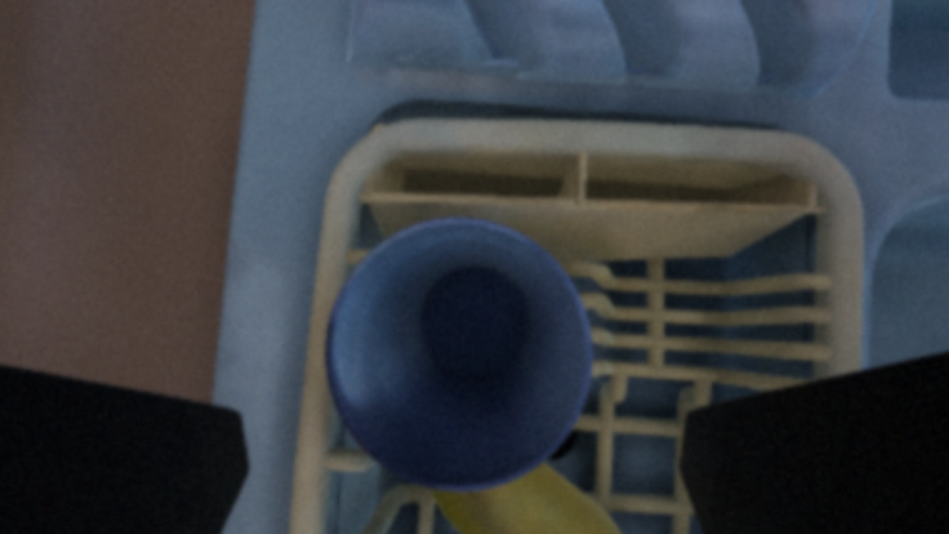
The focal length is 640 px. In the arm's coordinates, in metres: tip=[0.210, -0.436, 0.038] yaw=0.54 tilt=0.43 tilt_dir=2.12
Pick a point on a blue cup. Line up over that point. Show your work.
Blue cup: at (443, 383)
Spot straight below the gripper: (474, 352)
Gap right in the image ≈ -0.009 m
Gap up in the image ≈ -0.007 m
Image right, in the arm's axes = (cos(yaw), sin(yaw)) = (cos(0.54), sin(0.54)) = (0.858, 0.514)
Image up, in the arm's axes = (-sin(yaw), cos(yaw)) = (-0.514, 0.858)
Move = gap right × image right + gap up × image up = -0.009 × (0.858, 0.514) + (-0.007) × (-0.514, 0.858) = (-0.004, -0.011) m
Target = tip + move = (0.210, -0.436) + (-0.004, -0.011) = (0.206, -0.447) m
Length of the move = √((-0.004)² + (-0.011)²) = 0.012 m
Lined up to begin with (within 0.02 m)? 0.012 < 0.02, so yes
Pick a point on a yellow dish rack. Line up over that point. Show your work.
Yellow dish rack: at (428, 173)
Spot straight below the gripper: (474, 352)
Gap right in the image ≈ -0.014 m
Gap up in the image ≈ 0.053 m
Image right, in the arm's axes = (cos(yaw), sin(yaw)) = (cos(0.54), sin(0.54)) = (0.858, 0.514)
Image up, in the arm's axes = (-sin(yaw), cos(yaw)) = (-0.514, 0.858)
Move = gap right × image right + gap up × image up = -0.014 × (0.858, 0.514) + 0.053 × (-0.514, 0.858) = (-0.039, 0.038) m
Target = tip + move = (0.210, -0.436) + (-0.039, 0.038) = (0.171, -0.398) m
Length of the move = √((-0.039)² + 0.038²) = 0.054 m
Lined up to begin with (within 0.02 m)? 0.054 ≥ 0.02, so no
